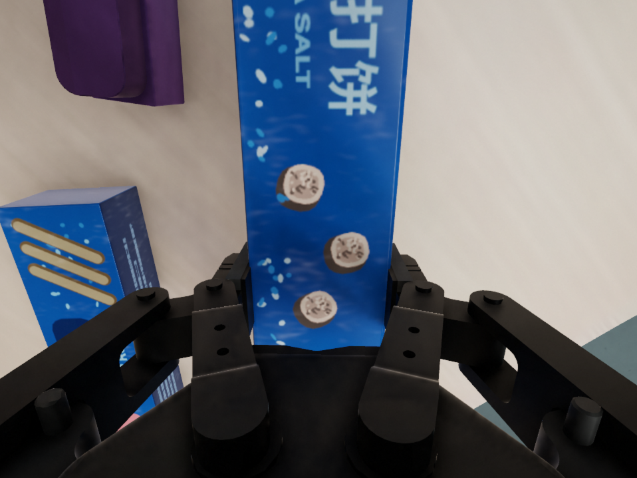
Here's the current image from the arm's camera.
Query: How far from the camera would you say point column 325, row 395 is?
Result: Depth: 7.3 centimeters.
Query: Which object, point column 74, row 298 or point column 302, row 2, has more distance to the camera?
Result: I think point column 74, row 298.
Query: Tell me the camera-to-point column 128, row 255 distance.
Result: Looks like 20.5 centimeters.
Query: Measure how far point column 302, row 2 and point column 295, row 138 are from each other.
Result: Straight line: 3.5 centimeters.
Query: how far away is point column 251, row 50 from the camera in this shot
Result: Around 10.5 centimeters.
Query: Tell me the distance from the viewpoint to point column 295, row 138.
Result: Its depth is about 11.3 centimeters.
